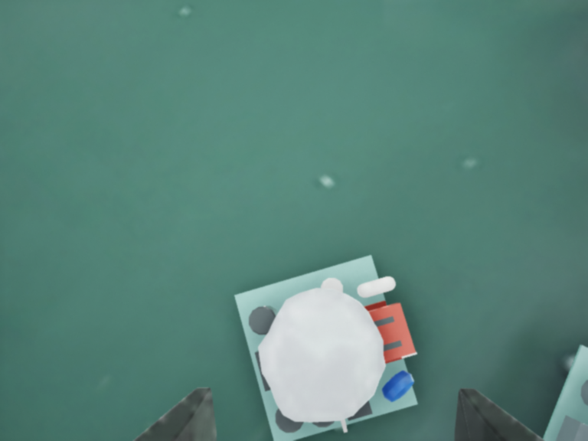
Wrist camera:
Looking through the camera, the circuit board at (294, 325) is about 142 mm away.
The spot at pixel (357, 309) is at a depth of 144 mm.
Measured from the camera, the spot at pixel (322, 347) is 141 mm away.
Comparing the spot at pixel (240, 310) and the spot at pixel (204, 413), the smaller distance from the camera belongs to the spot at pixel (204, 413).
The depth of the spot at pixel (391, 353) is 149 mm.
The photo places the spot at pixel (262, 357) at a depth of 145 mm.
From the spot at pixel (240, 310) to the circuit board at (294, 325) it is 26 mm.
